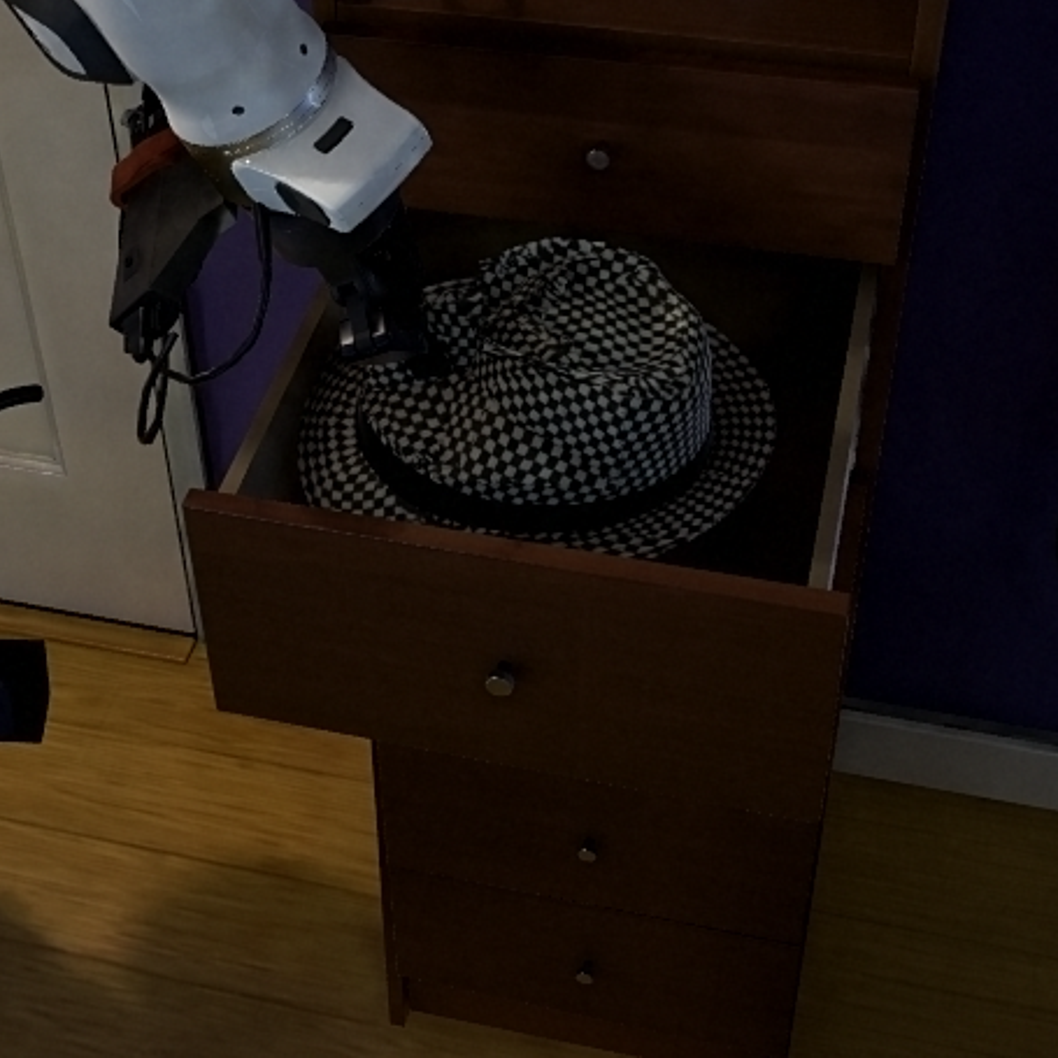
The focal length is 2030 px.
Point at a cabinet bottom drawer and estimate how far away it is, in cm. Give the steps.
Position in the image: (570, 947)
Edges: (393, 925), (792, 1000)
Span in the image = √((792 - 393)² + (1000 - 925)²) = 406 px
True span ≈ 35.2 cm
Depth = focal length × true span / span in the image = 2030 × 35.2 / 406 = 176.0 cm
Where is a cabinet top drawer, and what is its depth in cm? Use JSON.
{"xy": [812, 191], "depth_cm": 118.7}
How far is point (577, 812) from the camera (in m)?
1.63
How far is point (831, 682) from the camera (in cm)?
104.4
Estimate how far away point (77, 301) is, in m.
2.02
